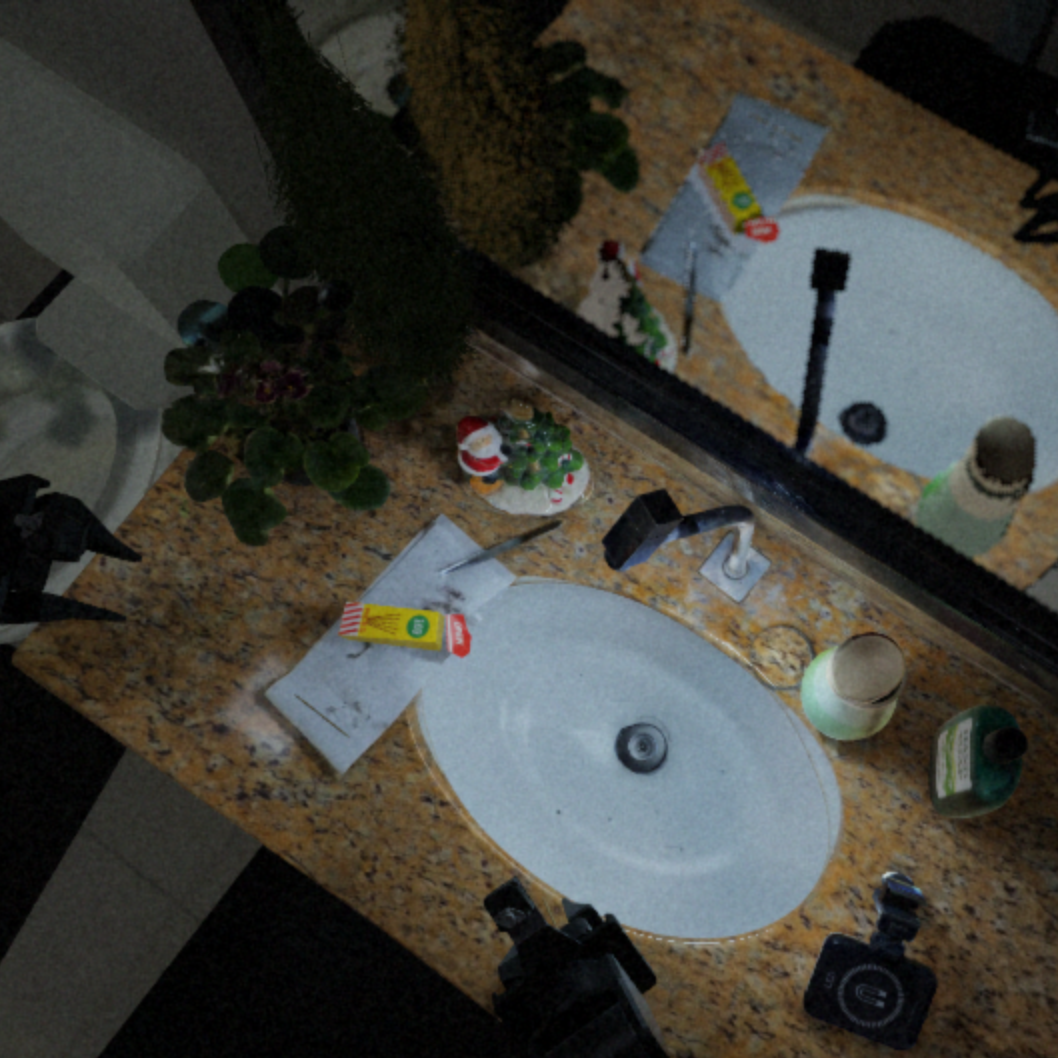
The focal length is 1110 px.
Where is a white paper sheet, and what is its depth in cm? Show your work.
Location: (393, 675)
Endpoints: (326, 632), (403, 709)
Size in the image = sqrt((403 - 326)^2 + (709 - 632)^2) = 109 px
Actual size: about 9.9 cm
Depth = focal length * actual size / size in the image = 1110 * 9.9 / 109 = 100.8 cm
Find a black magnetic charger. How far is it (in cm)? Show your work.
Location: (883, 981)
Endpoints: (854, 1033), (912, 882)
Size in the image = sqrt((912 - 854)^2 + (1033 - 882)^2) = 162 px
Actual size: about 12.5 cm
Depth = focal length * actual size / size in the image = 1110 * 12.5 / 162 = 85.6 cm
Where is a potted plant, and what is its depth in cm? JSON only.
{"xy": [305, 423], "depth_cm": 93.9}
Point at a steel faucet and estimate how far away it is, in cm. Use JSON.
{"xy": [627, 543], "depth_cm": 74.8}
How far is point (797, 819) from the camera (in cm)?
100.1
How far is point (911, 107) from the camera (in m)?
0.447
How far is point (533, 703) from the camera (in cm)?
107.9
